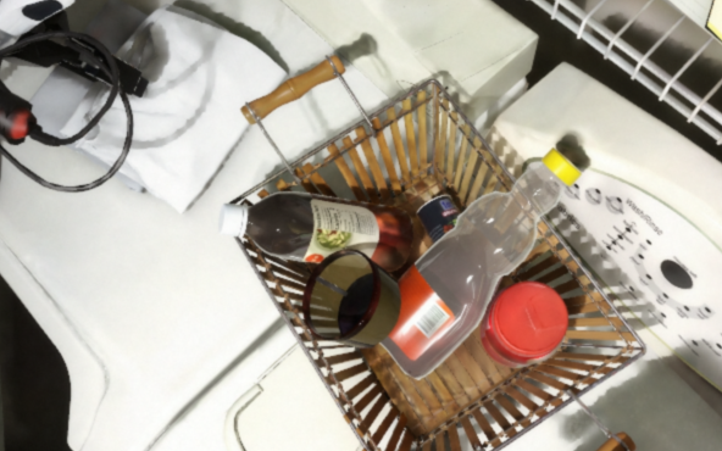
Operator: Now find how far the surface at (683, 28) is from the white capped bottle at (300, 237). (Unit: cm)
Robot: 62.2cm
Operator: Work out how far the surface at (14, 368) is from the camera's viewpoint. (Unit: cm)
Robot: 179.7cm
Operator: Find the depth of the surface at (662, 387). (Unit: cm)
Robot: 79.6cm
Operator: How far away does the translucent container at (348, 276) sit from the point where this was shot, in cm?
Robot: 80.0cm
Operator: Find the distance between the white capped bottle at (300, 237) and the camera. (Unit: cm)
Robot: 75.6cm
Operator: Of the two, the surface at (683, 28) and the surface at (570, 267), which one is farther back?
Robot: the surface at (683, 28)
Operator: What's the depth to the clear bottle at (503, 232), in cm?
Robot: 71.8cm
